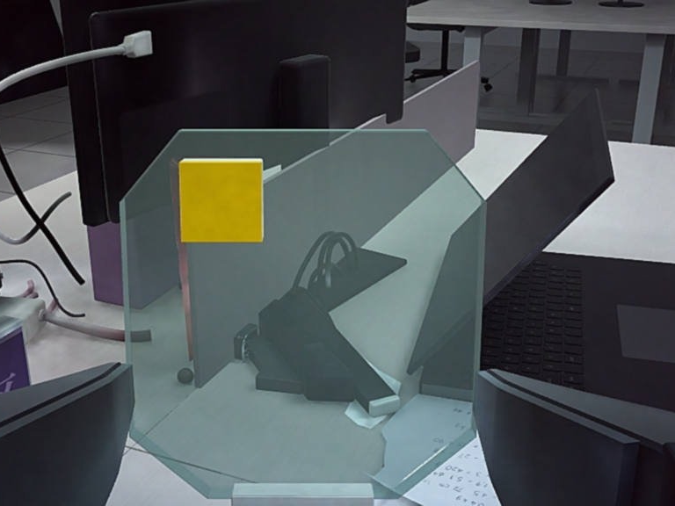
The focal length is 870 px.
The real-world distance between the pane @ x=236, y=286 and the spot at x=293, y=16 is approximately 80 cm.
The real-world distance between the spot at x=623, y=177 and the spot at x=634, y=274 is approximately 46 cm.
The real-world distance between the spot at x=604, y=333 and the spot at x=5, y=306 is approximately 61 cm.
The real-world distance between the spot at x=307, y=14 and the spot at x=655, y=453 is approximately 89 cm.
Relative to the camera, the spot at x=307, y=14 sits at a depth of 95 cm.
